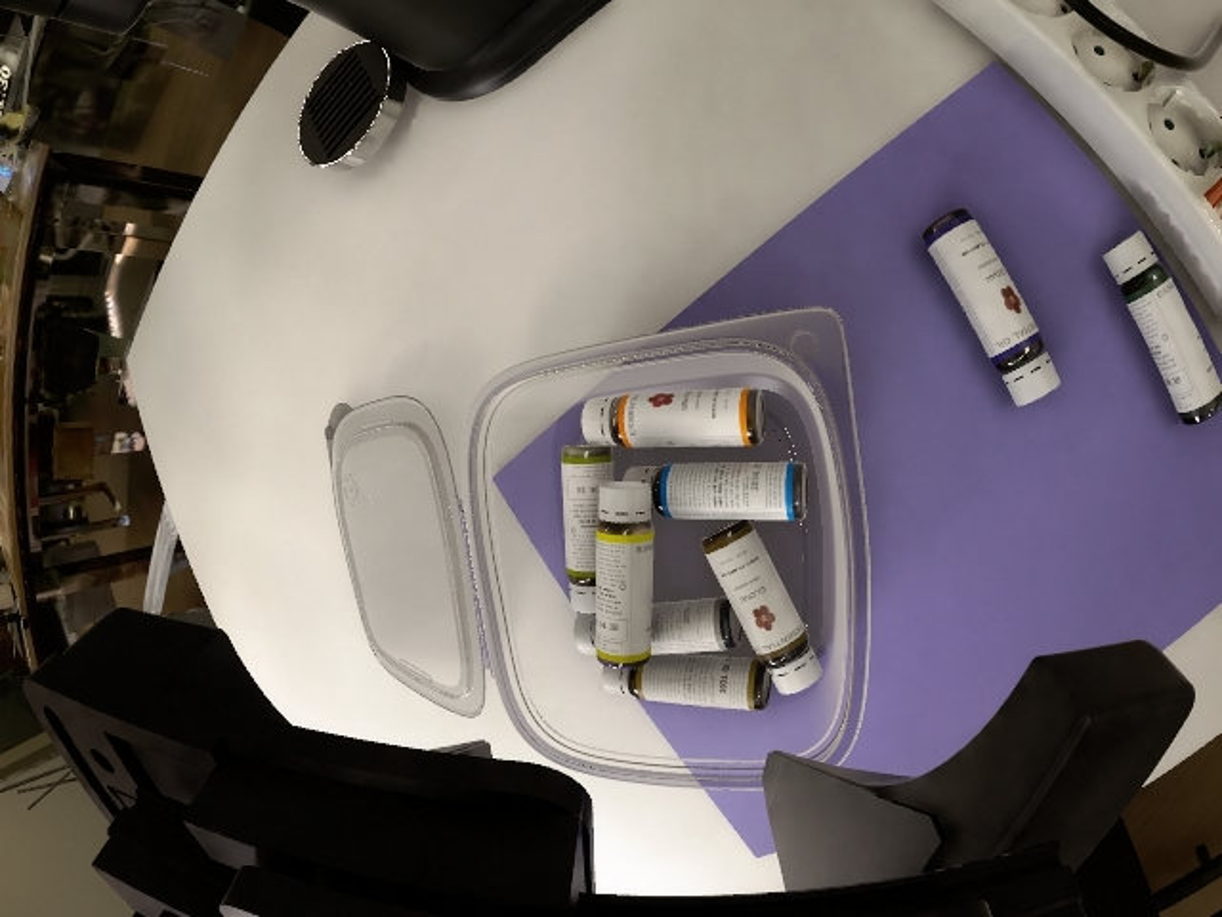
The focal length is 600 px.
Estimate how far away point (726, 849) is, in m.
0.281
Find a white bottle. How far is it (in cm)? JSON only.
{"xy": [699, 495], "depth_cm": 24.2}
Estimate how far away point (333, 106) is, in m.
0.307
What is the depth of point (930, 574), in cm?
22.6
